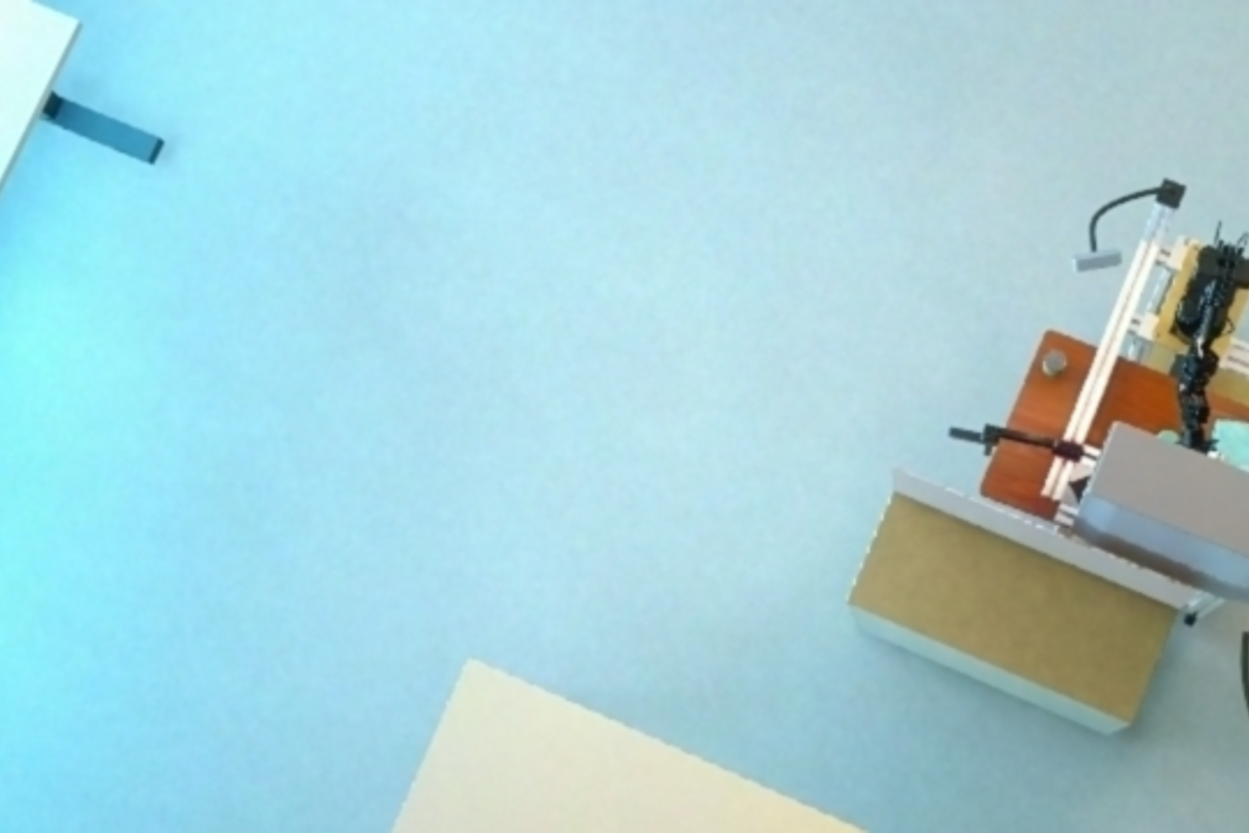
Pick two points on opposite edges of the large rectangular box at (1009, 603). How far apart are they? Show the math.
Actual size ≈ 62.7 cm
Edges: (869, 546), (1156, 664)
Apparent size = √((1156 − 869)² + (664 − 546)²) = 310 px
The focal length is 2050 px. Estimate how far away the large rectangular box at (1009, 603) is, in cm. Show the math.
Distance from the camera = focal length × actual size ÷ apparent size = 2050 × 62.7 ÷ 310 = 414.6 cm
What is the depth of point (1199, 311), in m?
3.942
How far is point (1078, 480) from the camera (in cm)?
411.5
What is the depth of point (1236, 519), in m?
3.583
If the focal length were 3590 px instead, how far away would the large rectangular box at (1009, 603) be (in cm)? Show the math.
Distance from the camera = focal length × actual size ÷ apparent size = 3590 × 62.7 ÷ 310 = 726.1 cm
